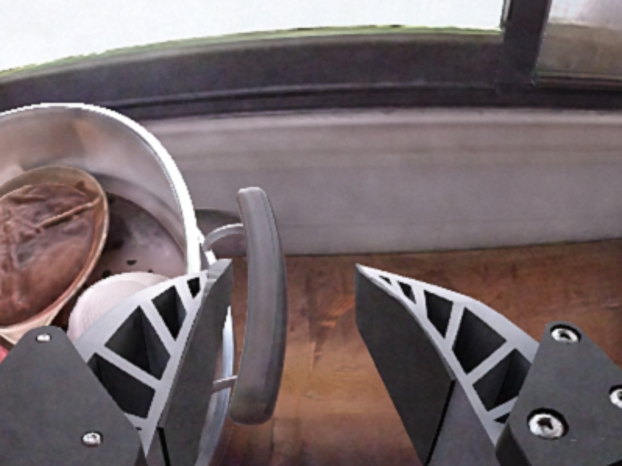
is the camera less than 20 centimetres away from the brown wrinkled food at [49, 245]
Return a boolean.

False

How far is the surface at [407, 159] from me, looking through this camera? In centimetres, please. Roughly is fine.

41 centimetres

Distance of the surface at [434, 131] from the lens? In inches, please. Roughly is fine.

15 inches

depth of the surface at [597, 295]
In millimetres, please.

480 millimetres

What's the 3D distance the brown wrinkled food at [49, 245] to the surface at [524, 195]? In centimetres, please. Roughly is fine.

47 centimetres

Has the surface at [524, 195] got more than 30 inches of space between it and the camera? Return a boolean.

False

